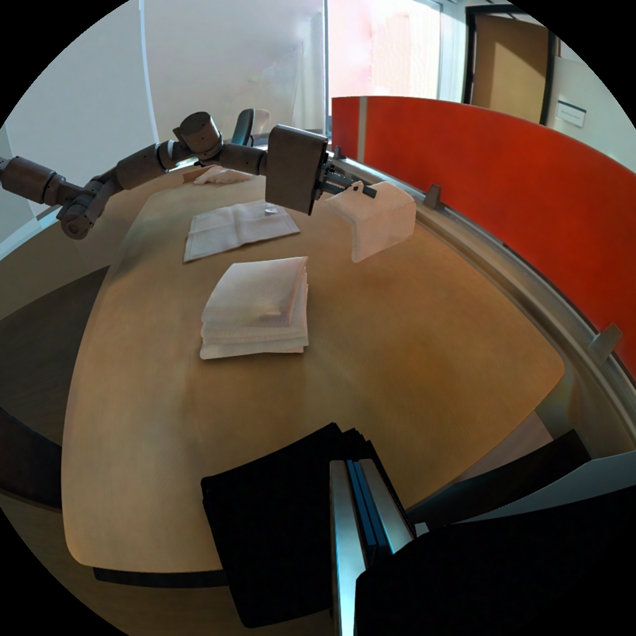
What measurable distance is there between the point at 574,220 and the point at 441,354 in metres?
0.40

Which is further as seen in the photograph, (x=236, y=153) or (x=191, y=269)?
(x=191, y=269)

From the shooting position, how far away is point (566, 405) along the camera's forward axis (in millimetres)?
350

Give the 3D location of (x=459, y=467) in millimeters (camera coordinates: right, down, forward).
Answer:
(178, 189, 247)

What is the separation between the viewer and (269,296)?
0.35 meters

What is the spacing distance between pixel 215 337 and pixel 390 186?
1.314 feet

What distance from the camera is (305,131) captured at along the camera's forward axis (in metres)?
0.33

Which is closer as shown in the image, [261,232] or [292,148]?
[292,148]

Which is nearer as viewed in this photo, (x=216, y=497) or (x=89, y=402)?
(x=216, y=497)

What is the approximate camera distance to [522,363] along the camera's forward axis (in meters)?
0.34

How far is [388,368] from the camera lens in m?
0.35

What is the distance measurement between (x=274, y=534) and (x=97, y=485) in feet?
0.98

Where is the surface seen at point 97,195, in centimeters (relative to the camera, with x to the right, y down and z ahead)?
(-41.0, -22.6, 30.7)

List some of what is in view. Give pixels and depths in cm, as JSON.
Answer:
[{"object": "folded white towel", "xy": [228, 350], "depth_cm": 35.2}, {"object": "office chair", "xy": [241, 125], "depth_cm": 131.9}]

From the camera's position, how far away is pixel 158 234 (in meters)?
0.68

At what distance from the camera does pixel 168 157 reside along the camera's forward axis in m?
0.34

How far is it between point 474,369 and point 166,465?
0.47m

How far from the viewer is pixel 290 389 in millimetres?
336
